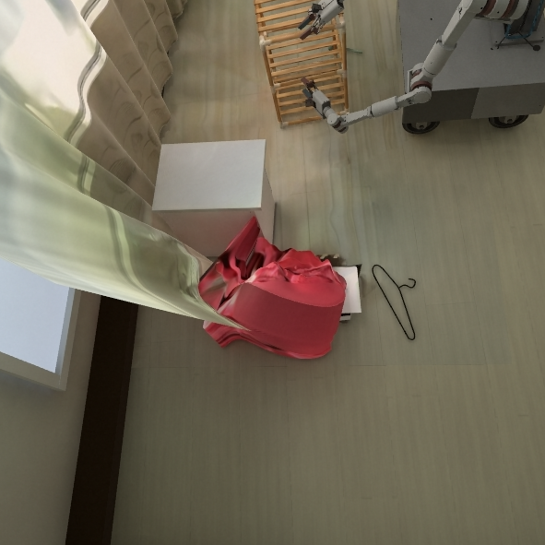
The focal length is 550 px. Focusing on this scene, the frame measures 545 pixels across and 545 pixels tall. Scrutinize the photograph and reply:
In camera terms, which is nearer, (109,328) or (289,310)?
(289,310)

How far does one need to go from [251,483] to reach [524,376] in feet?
3.66

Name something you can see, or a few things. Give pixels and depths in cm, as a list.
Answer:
- red blanket (256,273): 204.6 cm
- wooden slatted shelf rack (265,41): 217.8 cm

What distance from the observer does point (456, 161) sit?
2.46 m

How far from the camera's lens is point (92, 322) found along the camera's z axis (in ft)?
7.60

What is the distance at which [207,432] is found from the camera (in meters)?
2.18

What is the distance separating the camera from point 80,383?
2.20m

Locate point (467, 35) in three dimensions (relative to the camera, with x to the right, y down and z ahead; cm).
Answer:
(79.3, -96.1, 223.5)

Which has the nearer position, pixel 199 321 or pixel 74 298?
pixel 74 298

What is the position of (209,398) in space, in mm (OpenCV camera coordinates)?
(-257, 517, 2233)

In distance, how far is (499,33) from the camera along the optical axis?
7.205 feet

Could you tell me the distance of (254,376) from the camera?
223.9 centimetres

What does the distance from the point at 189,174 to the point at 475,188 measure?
4.066 feet

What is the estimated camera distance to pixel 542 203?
2.33 m

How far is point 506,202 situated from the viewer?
7.721 feet

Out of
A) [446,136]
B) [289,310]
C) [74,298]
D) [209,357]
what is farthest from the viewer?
[446,136]

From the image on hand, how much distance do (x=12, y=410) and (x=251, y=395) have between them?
34.73 inches

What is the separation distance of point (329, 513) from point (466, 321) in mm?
909
